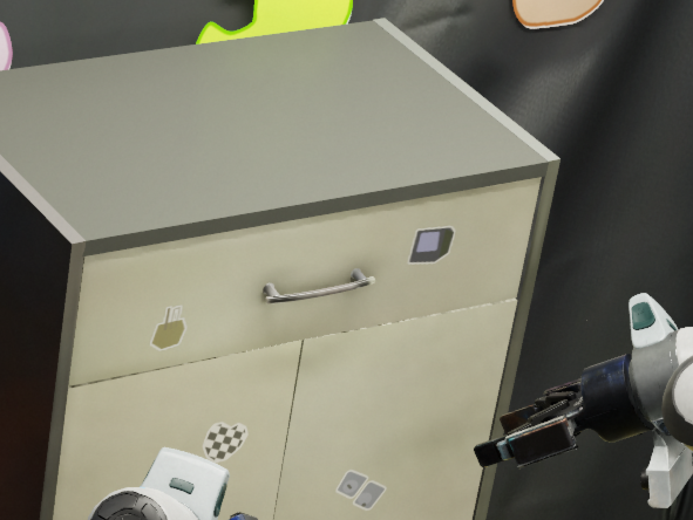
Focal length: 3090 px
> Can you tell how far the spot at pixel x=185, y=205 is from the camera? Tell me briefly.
Estimated at 2.8 metres.
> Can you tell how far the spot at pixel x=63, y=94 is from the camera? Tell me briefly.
Estimated at 3.0 metres.
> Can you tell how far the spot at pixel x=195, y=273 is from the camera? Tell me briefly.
Estimated at 2.8 metres.
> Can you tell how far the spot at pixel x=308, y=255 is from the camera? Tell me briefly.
Estimated at 2.9 metres.
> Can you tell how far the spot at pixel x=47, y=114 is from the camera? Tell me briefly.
Estimated at 2.9 metres.
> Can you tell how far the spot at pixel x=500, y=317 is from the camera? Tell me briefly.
Estimated at 3.1 metres.
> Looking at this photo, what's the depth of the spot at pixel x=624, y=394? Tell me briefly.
Somewhere near 2.9 metres.
